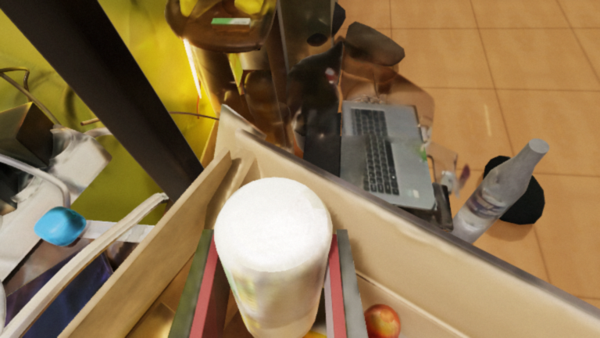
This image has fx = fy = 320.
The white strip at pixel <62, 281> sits 19.3 centimeters from the gripper's fingertips.
